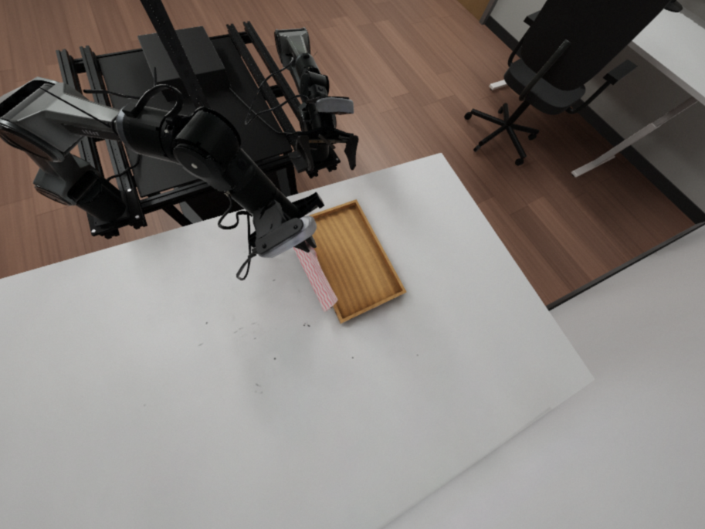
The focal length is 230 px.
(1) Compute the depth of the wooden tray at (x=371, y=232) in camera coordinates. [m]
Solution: 0.701
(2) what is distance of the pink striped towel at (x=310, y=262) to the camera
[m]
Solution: 0.572
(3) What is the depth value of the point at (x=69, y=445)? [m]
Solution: 0.472
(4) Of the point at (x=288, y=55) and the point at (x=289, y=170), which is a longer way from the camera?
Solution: point at (x=289, y=170)
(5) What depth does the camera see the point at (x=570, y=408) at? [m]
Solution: 0.617
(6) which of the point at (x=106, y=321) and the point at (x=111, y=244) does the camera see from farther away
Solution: point at (x=111, y=244)
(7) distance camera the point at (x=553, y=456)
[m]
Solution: 0.507
